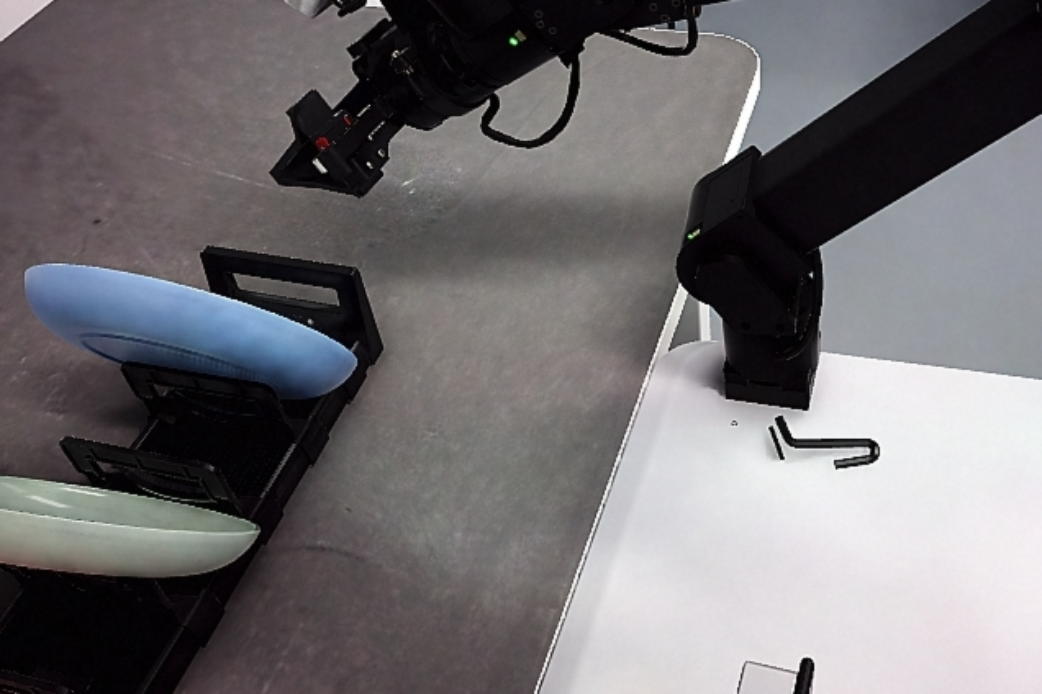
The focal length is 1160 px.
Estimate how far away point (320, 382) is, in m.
0.69
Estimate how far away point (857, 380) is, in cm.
75.9
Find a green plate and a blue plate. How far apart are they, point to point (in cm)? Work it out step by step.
Green plate: pixel (53, 518), depth ~ 52.5 cm
Blue plate: pixel (118, 328), depth ~ 62.5 cm
Gap across the image ~ 8.1 cm
Depth gap = 62.5 - 52.5 = 10.0 cm
Total distance = sqrt(gap across the image**2 + depth gap**2) = sqrt(8.1**2 + 10.0**2) = 12.9 cm
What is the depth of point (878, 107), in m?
0.60
